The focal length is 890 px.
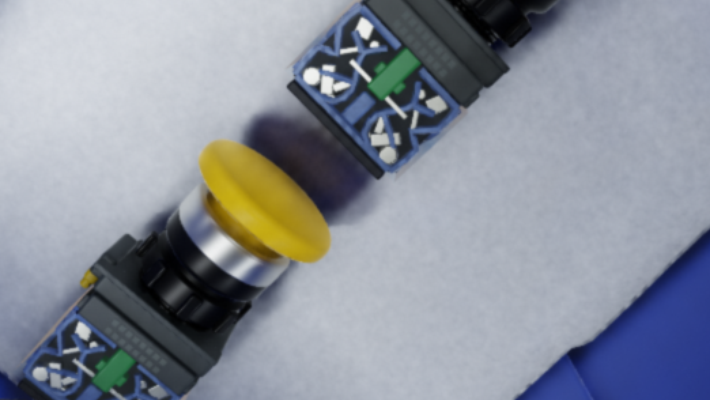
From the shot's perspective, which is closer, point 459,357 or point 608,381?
point 608,381

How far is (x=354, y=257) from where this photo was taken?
0.241 m

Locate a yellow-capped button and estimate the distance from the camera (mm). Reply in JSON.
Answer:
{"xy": [138, 374], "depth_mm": 217}

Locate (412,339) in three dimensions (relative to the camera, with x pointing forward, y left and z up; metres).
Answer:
(0.245, -0.016, -0.039)

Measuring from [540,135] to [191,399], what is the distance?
12.1 cm

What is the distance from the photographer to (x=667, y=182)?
233mm

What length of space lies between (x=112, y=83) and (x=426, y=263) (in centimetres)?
9.5

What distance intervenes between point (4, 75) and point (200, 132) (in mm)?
52

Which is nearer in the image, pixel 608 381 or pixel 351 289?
pixel 608 381

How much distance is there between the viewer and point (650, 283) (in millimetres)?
235

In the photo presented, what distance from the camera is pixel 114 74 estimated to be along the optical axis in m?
0.234

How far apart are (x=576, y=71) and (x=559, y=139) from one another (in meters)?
0.018

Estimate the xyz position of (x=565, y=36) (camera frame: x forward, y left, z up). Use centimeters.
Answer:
(22.6, -5.4, 4.2)

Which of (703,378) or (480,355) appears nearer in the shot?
(703,378)

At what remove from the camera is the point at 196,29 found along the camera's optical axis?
230 mm

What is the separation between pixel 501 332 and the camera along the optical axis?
0.243 m

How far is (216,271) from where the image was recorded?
0.686 ft

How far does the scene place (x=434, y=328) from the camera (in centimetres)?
24.4
